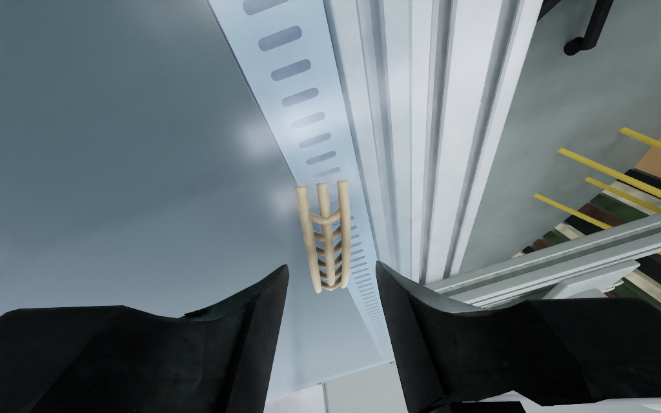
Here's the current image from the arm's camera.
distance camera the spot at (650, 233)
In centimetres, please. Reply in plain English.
Along the camera's viewing axis, the spot at (650, 233) is 22.4 cm out.
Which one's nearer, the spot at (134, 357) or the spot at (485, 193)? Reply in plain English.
Of the spot at (134, 357) and the spot at (485, 193), nearest the camera position is the spot at (134, 357).
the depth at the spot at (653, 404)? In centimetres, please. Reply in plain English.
From where the picture was taken, the spot at (653, 404) is about 19.9 cm away.
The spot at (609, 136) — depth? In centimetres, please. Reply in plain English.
Relative to the camera, the spot at (609, 136) sits at a depth of 118.1 cm.
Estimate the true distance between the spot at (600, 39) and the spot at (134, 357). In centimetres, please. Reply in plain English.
The Euclidean distance from the spot at (600, 39) to the spot at (134, 357) measures 156.7 cm.
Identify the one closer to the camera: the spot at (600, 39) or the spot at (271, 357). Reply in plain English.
Out of the spot at (600, 39) and the spot at (271, 357), closest to the camera is the spot at (271, 357).
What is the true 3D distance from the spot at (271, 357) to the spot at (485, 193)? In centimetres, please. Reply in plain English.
distance from the spot at (271, 357) to the spot at (485, 193) is roughly 161.0 cm
